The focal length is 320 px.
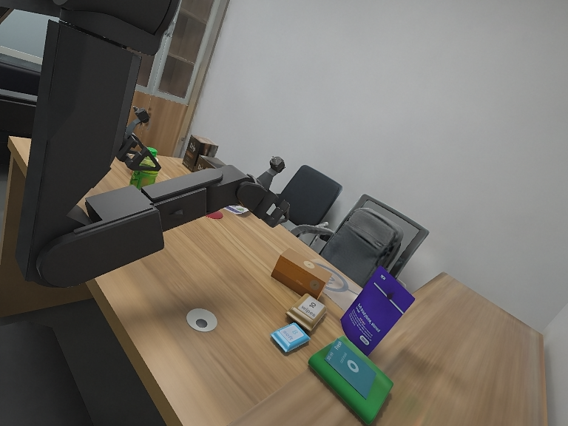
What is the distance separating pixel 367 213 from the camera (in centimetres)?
176.6

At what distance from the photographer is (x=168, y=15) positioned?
38.4 cm

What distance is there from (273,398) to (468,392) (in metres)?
0.572

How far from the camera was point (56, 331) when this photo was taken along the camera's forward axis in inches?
53.31

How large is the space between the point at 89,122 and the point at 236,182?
28.2 centimetres

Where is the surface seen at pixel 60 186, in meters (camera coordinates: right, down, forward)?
(-0.279, -0.033, 0.397)

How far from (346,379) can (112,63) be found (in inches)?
26.22

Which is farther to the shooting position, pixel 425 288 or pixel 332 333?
pixel 425 288

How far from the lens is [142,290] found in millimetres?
679

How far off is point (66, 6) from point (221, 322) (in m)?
0.584

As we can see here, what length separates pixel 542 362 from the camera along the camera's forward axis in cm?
116.3

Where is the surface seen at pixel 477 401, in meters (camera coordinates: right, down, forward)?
(0.488, 0.477, 0.803)

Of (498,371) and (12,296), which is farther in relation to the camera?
(12,296)

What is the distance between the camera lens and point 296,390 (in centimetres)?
60.9

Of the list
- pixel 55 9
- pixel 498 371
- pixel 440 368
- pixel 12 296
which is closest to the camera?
pixel 55 9

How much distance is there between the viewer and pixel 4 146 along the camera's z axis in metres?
2.064

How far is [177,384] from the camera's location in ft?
1.717
